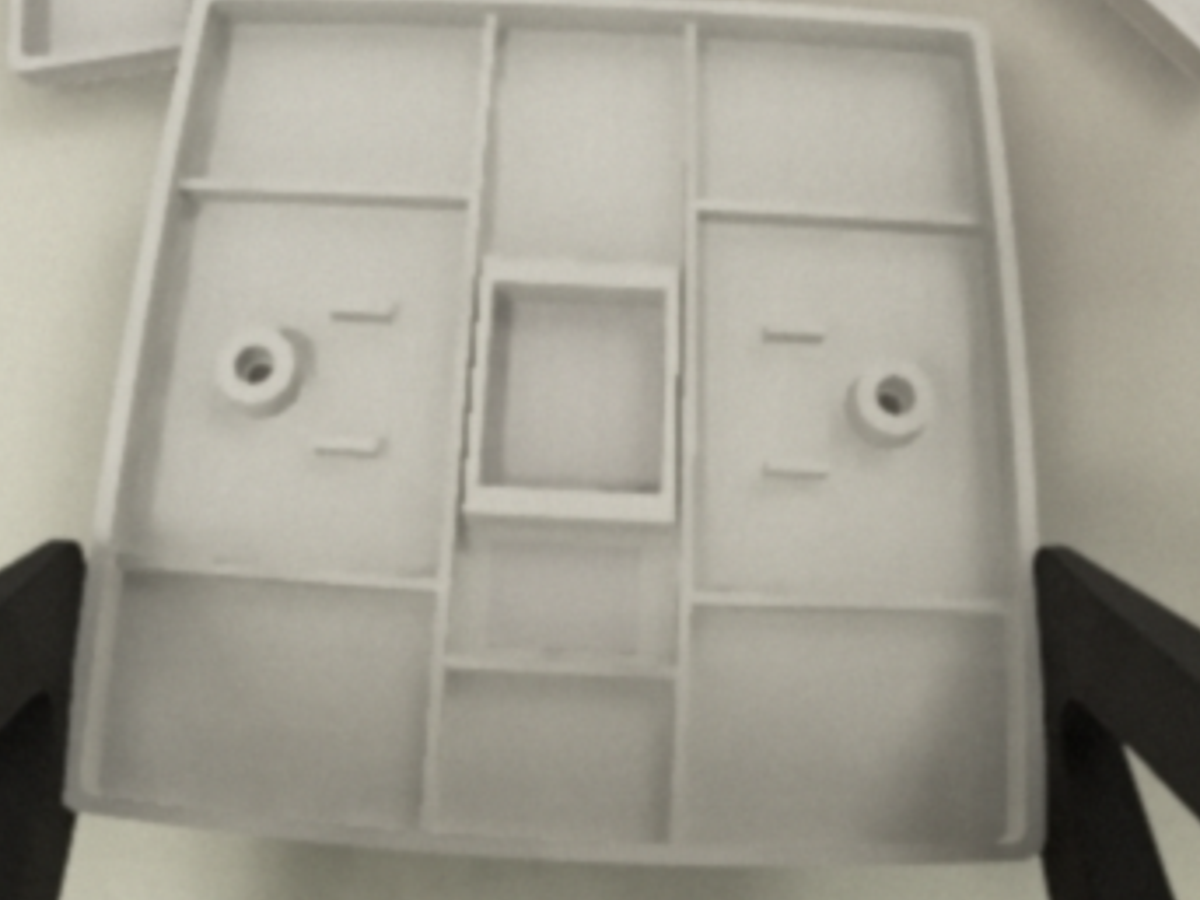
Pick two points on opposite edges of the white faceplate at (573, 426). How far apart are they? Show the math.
True size ≈ 9.1 cm
Endpoints: (112, 405), (1031, 447)
Size in the image = √((1031 - 112)² + (447 - 405)²) = 920 px
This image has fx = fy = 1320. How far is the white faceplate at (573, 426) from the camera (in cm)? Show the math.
Distance = focal length · true size / size in the image = 1320 · 9.1 / 920 = 13.1 cm
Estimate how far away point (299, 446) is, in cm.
12.6
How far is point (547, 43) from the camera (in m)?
0.144
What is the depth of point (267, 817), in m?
0.107
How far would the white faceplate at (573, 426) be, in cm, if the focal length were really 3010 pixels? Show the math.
Distance = focal length · true size / size in the image = 3010 · 9.1 / 920 = 29.8 cm
